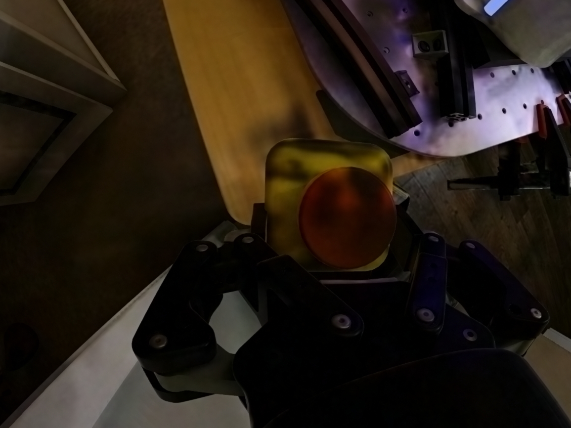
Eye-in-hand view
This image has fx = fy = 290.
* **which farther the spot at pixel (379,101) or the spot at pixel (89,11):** spot at pixel (89,11)
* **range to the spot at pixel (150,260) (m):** 1.31
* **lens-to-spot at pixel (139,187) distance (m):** 1.27
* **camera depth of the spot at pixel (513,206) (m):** 1.38
